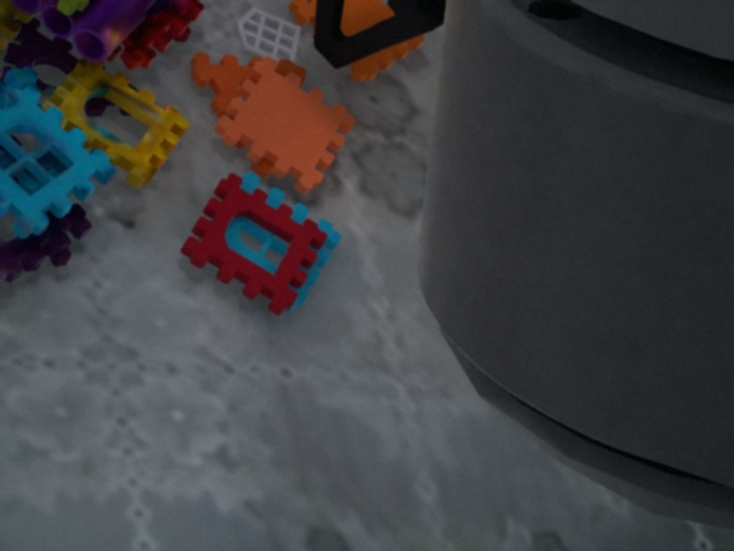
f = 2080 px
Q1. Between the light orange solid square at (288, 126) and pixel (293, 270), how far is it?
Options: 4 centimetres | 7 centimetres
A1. 7 centimetres

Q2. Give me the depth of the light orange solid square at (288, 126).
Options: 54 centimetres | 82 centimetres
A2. 82 centimetres

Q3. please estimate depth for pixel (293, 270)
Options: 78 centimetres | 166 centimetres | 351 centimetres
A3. 78 centimetres

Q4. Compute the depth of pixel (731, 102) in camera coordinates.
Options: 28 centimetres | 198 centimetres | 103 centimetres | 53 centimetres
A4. 28 centimetres

